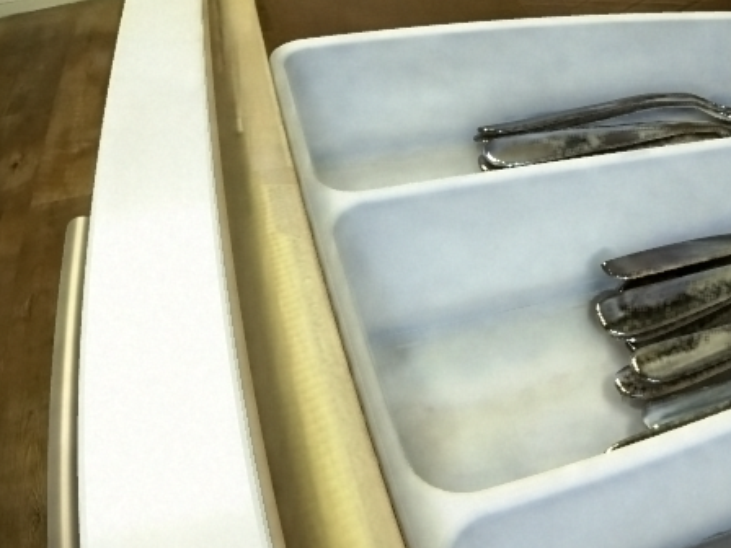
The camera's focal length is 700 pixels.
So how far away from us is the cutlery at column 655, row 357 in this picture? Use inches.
7.7in
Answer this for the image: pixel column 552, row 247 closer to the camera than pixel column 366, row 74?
Yes
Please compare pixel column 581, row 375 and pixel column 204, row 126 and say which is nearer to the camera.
Pixel column 204, row 126
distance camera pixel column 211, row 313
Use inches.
3.3in
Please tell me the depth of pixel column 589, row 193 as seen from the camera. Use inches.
7.9in
